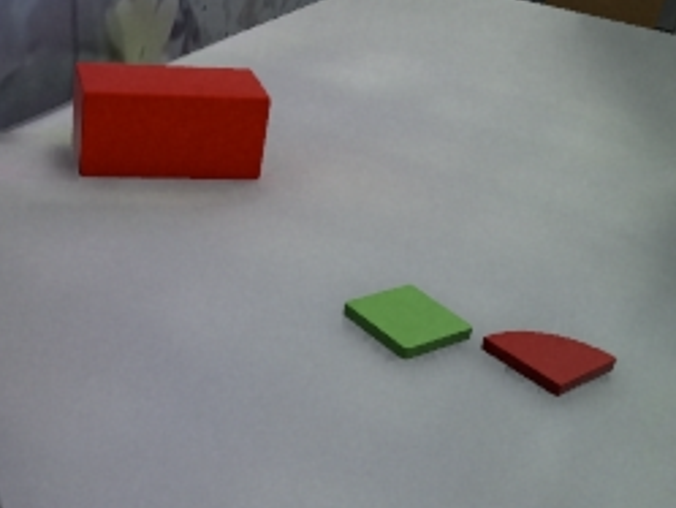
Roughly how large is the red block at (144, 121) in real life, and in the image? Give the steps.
True span ≈ 6.3 cm
Edge pixels: (73, 119), (268, 126)
Span in pixels = √((268 - 73)² + (126 - 119)²) = 195 px
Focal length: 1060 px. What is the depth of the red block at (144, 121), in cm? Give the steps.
Distance = focal length · true span / span in pixels = 1060 · 6.3 / 195 = 34.2 cm
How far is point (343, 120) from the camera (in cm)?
41.7
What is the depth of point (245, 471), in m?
0.23
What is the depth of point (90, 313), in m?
0.27
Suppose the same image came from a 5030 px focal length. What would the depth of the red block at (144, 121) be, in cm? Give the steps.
Distance = focal length · true span / span in pixels = 5030 · 6.3 / 195 = 162.5 cm
